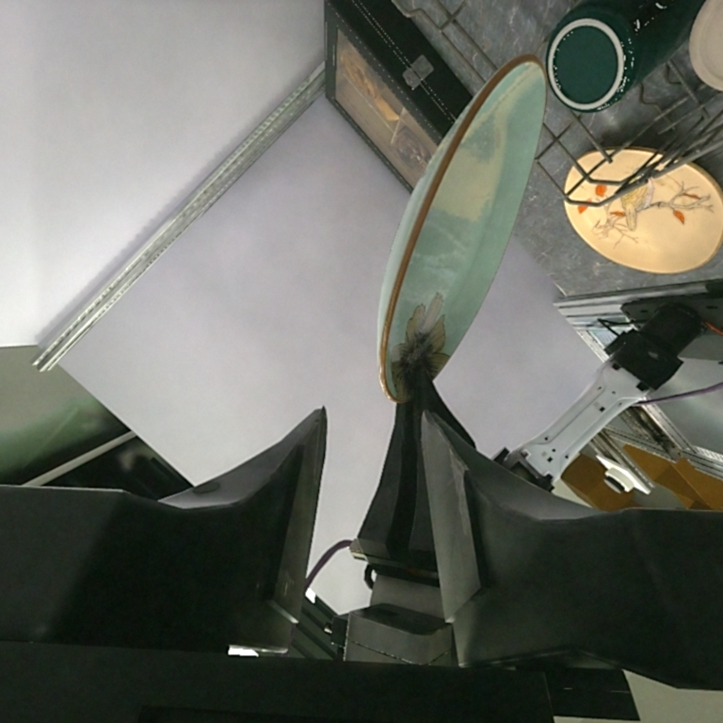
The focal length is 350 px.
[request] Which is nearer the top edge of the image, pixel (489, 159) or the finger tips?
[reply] Pixel (489, 159)
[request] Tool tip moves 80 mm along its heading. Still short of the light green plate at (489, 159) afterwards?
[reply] Yes
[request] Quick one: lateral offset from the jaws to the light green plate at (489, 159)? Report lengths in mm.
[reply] right: 65
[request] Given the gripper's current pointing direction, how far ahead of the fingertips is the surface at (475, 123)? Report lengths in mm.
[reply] 120
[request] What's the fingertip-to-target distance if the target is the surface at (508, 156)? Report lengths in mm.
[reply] 200
